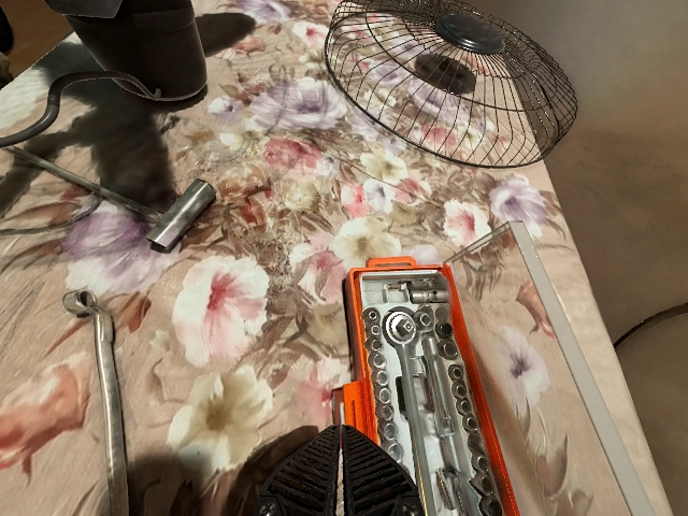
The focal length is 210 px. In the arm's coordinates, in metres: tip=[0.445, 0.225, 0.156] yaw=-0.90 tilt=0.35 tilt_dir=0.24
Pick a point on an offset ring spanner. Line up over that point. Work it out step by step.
Offset ring spanner: at (120, 497)
Where the gripper would land: (330, 401)
Error right in the picture ≈ -0.139 m
Error up in the picture ≈ -0.046 m
Picture right, in the arm's axes = (cos(yaw), sin(yaw)) = (cos(-0.90), sin(-0.90)) = (0.622, -0.783)
Picture up, in the arm's axes = (-sin(yaw), cos(yaw)) = (0.783, 0.622)
Move = error right * picture right + error up * picture up = -0.139 * (0.622, -0.783) + (-0.046) * (0.783, 0.622) = (-0.122, 0.080) m
New position = tip + move = (0.445, 0.225) + (-0.122, 0.080) = (0.323, 0.305) m
Length of the move = sqrt((-0.122)^2 + 0.080^2) = 0.146 m
Already lined up (within 0.02 m)? 0.146 >= 0.02, so no
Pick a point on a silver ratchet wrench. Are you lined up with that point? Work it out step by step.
Silver ratchet wrench: at (395, 327)
Where the gripper would land: (330, 401)
Error right in the picture ≈ 0.055 m
Error up in the picture ≈ 0.061 m
Picture right, in the arm's axes = (cos(yaw), sin(yaw)) = (cos(-0.90), sin(-0.90)) = (0.622, -0.783)
Picture up, in the arm's axes = (-sin(yaw), cos(yaw)) = (0.783, 0.622)
Move = error right * picture right + error up * picture up = 0.055 * (0.622, -0.783) + 0.061 * (0.783, 0.622) = (0.082, -0.005) m
New position = tip + move = (0.445, 0.225) + (0.082, -0.005) = (0.527, 0.220) m
Length of the move = sqrt(0.082^2 + (-0.005)^2) = 0.082 m
Lined up (within 0.02 m)? 0.082 >= 0.02, so no
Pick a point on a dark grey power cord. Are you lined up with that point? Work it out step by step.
Dark grey power cord: at (54, 104)
Where the gripper would land: (330, 401)
Error right in the picture ≈ -0.216 m
Error up in the picture ≈ 0.210 m
Picture right, in the arm's axes = (cos(yaw), sin(yaw)) = (cos(-0.90), sin(-0.90)) = (0.622, -0.783)
Picture up, in the arm's axes = (-sin(yaw), cos(yaw)) = (0.783, 0.622)
Move = error right * picture right + error up * picture up = -0.216 * (0.622, -0.783) + 0.210 * (0.783, 0.622) = (0.030, 0.300) m
New position = tip + move = (0.445, 0.225) + (0.030, 0.300) = (0.475, 0.525) m
Length of the move = sqrt(0.030^2 + 0.300^2) = 0.301 m
Lined up (within 0.02 m)? 0.301 >= 0.02, so no
